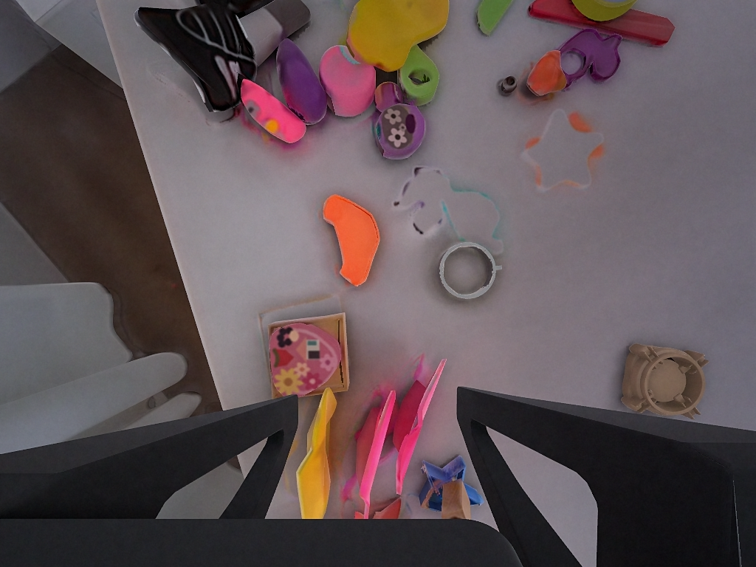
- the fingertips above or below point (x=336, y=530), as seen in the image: Above.
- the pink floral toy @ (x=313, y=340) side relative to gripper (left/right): Left.
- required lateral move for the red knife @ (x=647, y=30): Right.
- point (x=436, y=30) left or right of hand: Right.
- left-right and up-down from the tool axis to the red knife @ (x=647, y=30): Right by 20.0cm, then up by 23.9cm.
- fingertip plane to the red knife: 7.5cm.
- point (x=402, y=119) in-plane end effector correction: Right by 1.7cm, then up by 16.6cm.
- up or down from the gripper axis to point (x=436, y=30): Up.
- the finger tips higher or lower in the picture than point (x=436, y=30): Lower.
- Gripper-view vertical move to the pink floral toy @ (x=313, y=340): Up.
